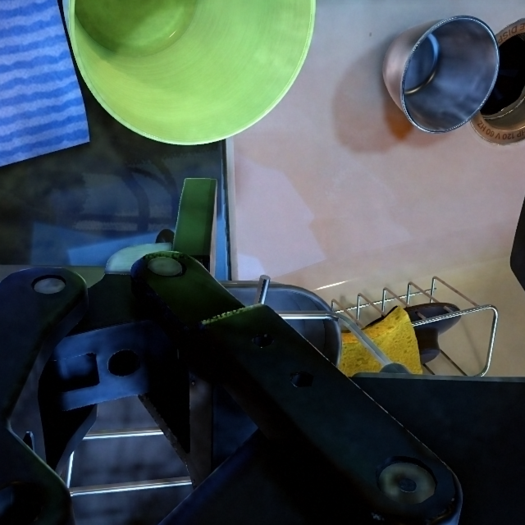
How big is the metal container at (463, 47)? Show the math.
Physical size ≈ 8.9 cm
Opposite edges: (392, 98), (497, 45)
Size in pixels = √((497 - 392)² + (98 - 45)²) = 118 px
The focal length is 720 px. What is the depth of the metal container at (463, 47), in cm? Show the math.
Distance from the camera = focal length · physical size / size in pixels = 720 · 8.9 / 118 = 54.3 cm
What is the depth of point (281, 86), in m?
0.23
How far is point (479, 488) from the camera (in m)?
0.08
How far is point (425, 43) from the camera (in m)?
0.59
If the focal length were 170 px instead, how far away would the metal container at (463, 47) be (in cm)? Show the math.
Distance from the camera = focal length · physical size / size in pixels = 170 · 8.9 / 118 = 12.8 cm
